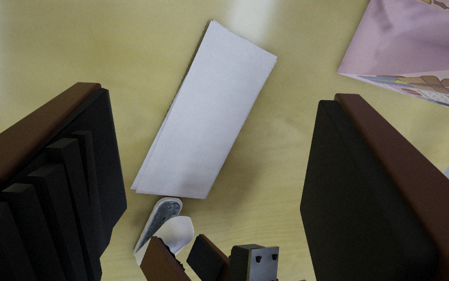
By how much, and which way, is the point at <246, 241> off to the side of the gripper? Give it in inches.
0.7 in right.
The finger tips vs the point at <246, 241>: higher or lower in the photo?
Higher.
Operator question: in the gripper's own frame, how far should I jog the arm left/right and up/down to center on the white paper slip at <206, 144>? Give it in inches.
0.8 in left, 4.0 in down.
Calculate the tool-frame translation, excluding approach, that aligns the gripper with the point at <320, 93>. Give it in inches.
3.4 in right, 3.3 in down.
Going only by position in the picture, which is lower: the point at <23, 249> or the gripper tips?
The point at <23, 249>.
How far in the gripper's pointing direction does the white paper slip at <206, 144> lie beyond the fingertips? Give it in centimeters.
17.9 cm.
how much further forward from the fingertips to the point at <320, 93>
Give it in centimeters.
25.6 cm.
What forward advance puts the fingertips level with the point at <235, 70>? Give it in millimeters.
190 mm.
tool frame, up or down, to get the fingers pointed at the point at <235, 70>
Down.
